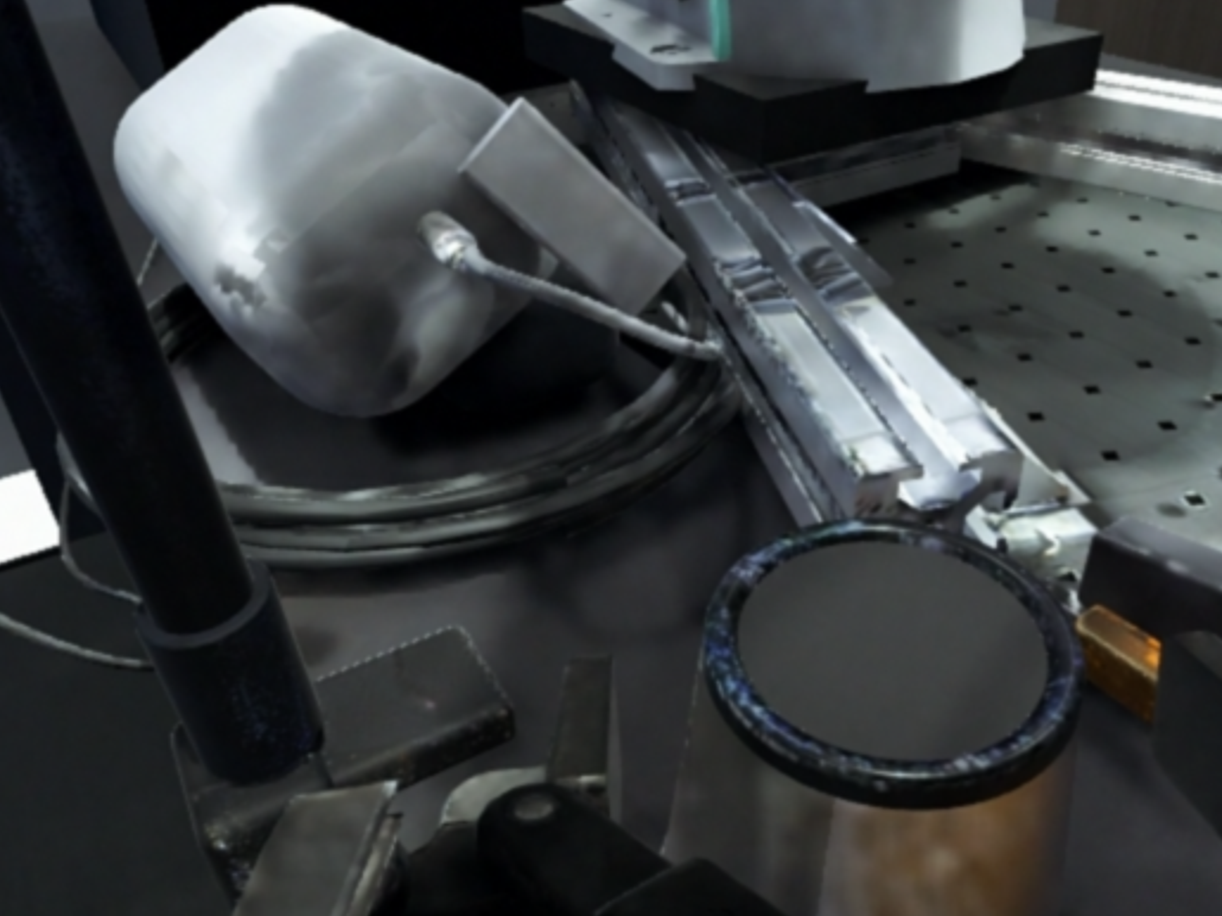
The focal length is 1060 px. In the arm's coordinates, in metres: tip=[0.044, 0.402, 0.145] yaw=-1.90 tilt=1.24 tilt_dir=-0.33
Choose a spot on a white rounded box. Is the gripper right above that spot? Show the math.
White rounded box: at (290, 141)
Where the gripper would land: (853, 872)
Gap right in the image ≈ -0.123 m
Gap up in the image ≈ 0.146 m
Image right, in the arm's axes = (cos(yaw), sin(yaw)) = (cos(-1.90), sin(-1.90)) = (-0.323, -0.946)
Image up, in the arm's axes = (-sin(yaw), cos(yaw)) = (0.946, -0.323)
Move = gap right × image right + gap up × image up = -0.123 × (-0.323, -0.946) + 0.146 × (0.946, -0.323) = (0.178, 0.069) m
New position = tip + move = (0.044, 0.402) + (0.178, 0.069) = (0.222, 0.471) m
Distance to move = √(0.178² + 0.069²) = 0.191 m
Lined up (within 0.02 m)? 0.191 ≥ 0.02, so no
